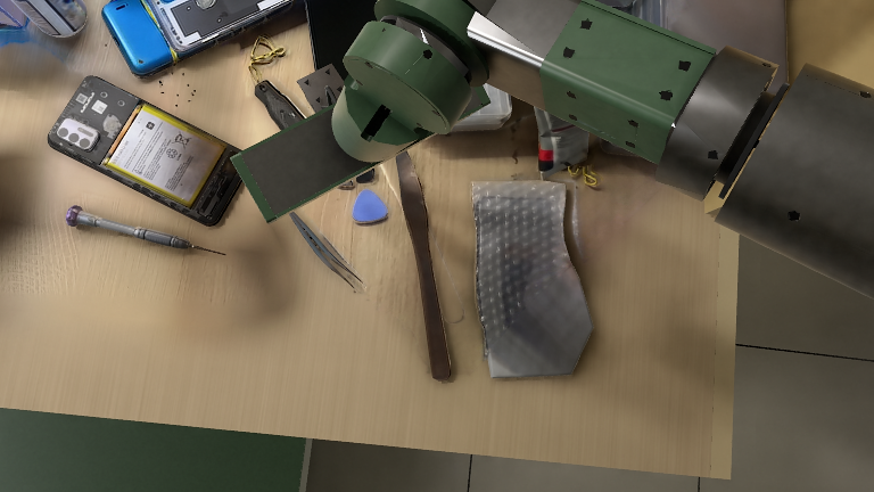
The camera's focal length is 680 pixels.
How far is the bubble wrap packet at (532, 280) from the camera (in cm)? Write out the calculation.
Actual span ≈ 18.0 cm
Endpoints: (528, 180), (537, 376)
Apparent span = sqrt((537 - 528)^2 + (376 - 180)^2) = 196 px
Depth = focal length * actual span / apparent span = 680 * 18.0 / 196 = 62.4 cm
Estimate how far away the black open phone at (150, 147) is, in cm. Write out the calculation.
Actual span ≈ 7.5 cm
Endpoints: (130, 187), (168, 112)
Apparent span = sqrt((168 - 130)^2 + (187 - 112)^2) = 84 px
Depth = focal length * actual span / apparent span = 680 * 7.5 / 84 = 60.7 cm
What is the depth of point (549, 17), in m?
0.24
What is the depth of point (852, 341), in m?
1.48
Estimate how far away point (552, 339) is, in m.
0.61
